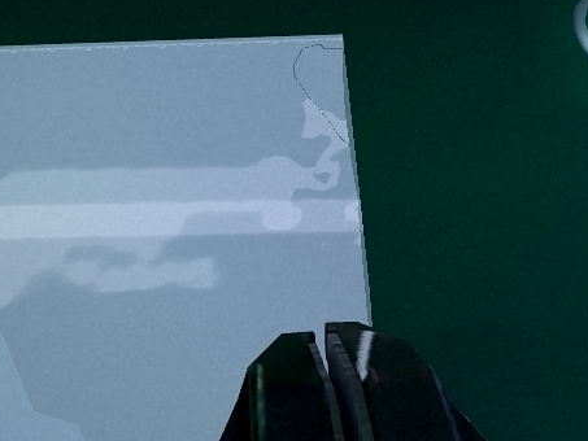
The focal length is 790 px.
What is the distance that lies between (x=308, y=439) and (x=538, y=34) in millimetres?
137

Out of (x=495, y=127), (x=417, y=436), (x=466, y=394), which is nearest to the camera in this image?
(x=417, y=436)

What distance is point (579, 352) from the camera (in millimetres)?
154

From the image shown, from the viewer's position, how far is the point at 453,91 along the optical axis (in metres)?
0.174

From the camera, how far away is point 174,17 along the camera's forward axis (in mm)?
177

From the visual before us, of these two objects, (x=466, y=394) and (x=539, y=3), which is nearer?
(x=466, y=394)

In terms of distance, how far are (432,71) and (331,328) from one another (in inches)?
3.47

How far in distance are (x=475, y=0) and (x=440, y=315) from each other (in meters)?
0.076

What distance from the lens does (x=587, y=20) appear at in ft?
0.601

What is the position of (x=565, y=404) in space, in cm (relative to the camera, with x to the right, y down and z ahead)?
(5.2, 3.5, 15.1)

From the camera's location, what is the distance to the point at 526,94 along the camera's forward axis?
0.574ft

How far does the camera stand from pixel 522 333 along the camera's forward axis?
155 millimetres

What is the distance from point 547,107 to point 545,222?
0.089 feet

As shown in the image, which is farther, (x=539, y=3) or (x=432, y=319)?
(x=539, y=3)

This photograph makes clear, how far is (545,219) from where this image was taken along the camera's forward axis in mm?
164

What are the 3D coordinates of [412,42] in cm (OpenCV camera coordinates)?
(2.6, -4.0, 17.8)

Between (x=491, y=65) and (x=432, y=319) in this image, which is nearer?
(x=432, y=319)

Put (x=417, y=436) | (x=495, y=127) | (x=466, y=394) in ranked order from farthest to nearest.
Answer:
(x=495, y=127)
(x=466, y=394)
(x=417, y=436)

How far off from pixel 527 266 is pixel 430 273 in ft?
0.066

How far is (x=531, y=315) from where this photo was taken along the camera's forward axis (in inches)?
6.16

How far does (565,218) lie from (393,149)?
0.038 meters

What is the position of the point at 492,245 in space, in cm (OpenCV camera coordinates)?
(4.0, 0.5, 16.2)

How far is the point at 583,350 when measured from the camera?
0.155 metres
